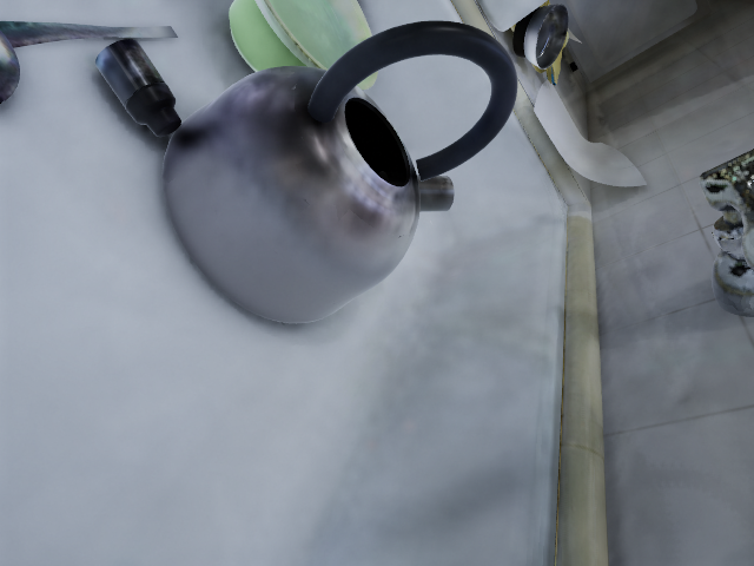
Sanity check: how long is the metal kettle really? Answer in inches. No need to be exact. -> 9 inches
Judging by the image, how wide do you think the metal kettle is? Answer in inches. No need to be exact. -> 6 inches
checking depth order, the white sheet at pixel column 548, row 101 or the metal utensil at pixel column 24, row 31 nearer the camera? -> the metal utensil
Am I right that the small black cylinder is wider than 3 inches? (Y/N) -> N
